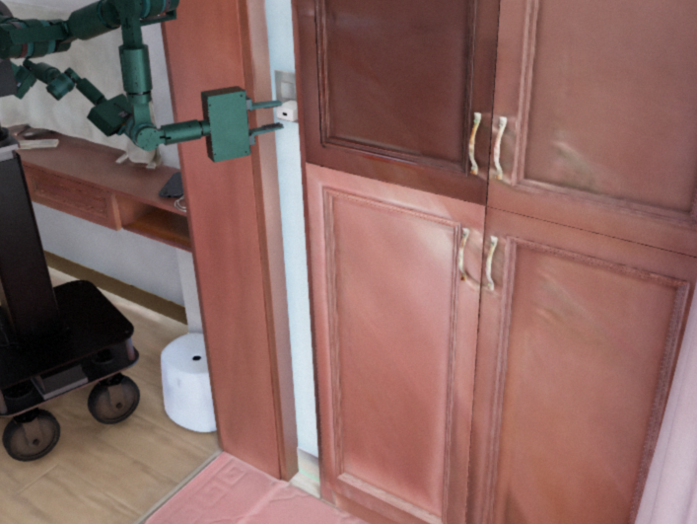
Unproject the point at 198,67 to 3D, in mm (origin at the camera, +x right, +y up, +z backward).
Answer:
(-358, 464, -1855)

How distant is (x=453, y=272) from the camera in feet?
5.47

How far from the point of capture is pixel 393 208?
1681 millimetres

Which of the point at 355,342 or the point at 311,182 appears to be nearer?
the point at 311,182

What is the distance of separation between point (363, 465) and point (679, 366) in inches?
41.40

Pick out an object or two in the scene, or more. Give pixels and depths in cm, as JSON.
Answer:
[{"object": "cupboard", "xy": [413, 386], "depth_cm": 189.6}, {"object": "drawer", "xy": [50, 196], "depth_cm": 271.0}]

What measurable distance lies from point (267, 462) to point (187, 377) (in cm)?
38.8

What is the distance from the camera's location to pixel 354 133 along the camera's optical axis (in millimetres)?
1674

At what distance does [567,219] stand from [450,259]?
294mm

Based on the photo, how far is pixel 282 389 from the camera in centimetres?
223.2

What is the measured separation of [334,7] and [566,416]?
3.220ft

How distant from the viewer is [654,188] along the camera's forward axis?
135.0 centimetres

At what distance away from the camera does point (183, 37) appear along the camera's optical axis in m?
1.84

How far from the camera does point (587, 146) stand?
138.6 cm

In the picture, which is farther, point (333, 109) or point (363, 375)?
point (363, 375)

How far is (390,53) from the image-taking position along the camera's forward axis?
5.045ft

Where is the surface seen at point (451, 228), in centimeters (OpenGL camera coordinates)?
(21.5, 7.0, -163.3)
